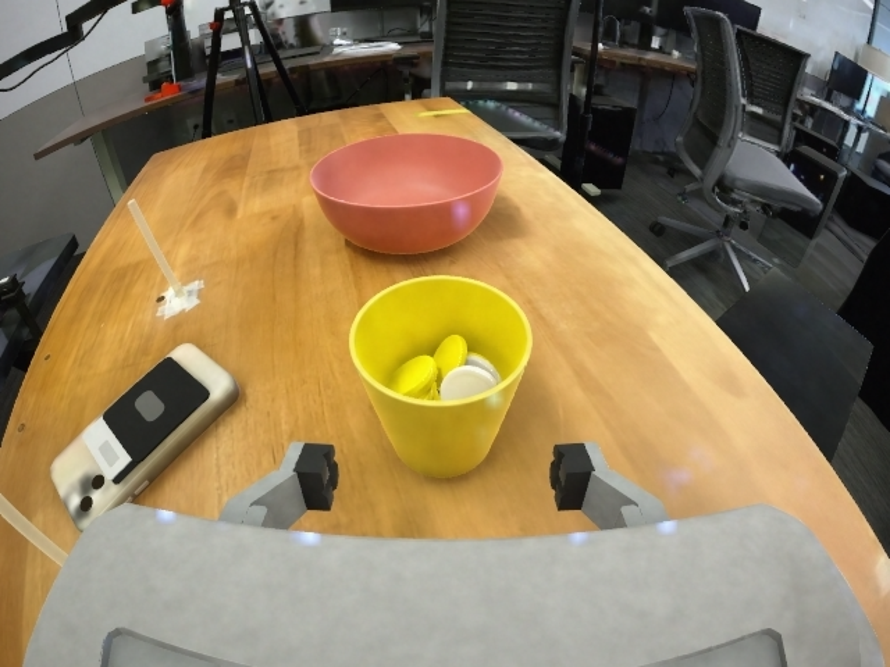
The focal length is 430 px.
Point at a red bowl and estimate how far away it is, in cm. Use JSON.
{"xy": [412, 182], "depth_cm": 44.0}
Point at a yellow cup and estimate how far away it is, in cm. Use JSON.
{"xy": [479, 309], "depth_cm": 21.2}
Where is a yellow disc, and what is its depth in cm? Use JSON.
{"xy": [408, 380], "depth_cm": 20.9}
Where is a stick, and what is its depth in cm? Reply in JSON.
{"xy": [35, 532], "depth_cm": 11.5}
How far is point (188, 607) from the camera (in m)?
0.068
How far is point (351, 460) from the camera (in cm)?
22.9
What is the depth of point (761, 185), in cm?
113.1
